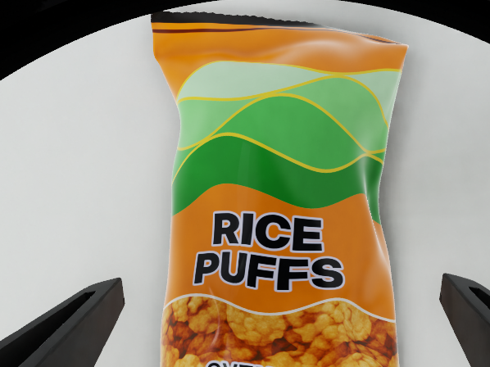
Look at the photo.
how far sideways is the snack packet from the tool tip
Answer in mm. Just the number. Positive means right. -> 7
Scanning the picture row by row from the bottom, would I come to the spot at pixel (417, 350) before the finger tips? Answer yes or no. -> yes
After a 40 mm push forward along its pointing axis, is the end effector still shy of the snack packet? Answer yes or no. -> no
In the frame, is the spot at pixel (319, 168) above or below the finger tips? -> above
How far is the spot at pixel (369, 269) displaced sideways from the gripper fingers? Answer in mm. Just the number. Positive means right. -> 28
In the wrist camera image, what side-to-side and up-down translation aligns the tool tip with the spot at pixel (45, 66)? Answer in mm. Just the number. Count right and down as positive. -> [-112, -61]
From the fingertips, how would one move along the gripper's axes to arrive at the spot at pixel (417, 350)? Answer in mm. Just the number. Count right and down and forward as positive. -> [53, 47, 38]
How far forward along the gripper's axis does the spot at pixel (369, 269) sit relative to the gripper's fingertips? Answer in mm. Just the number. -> 22
